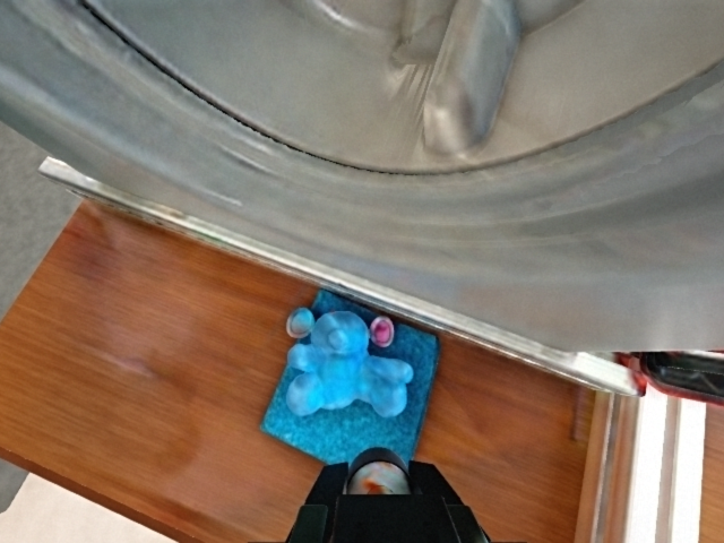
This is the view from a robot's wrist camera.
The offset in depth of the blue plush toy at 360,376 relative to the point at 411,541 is 13 cm.
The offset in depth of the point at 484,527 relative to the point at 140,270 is -5 cm.
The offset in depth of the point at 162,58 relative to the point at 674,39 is 6 cm.
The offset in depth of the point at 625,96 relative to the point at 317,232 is -8 cm.
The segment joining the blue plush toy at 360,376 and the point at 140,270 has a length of 19 cm.
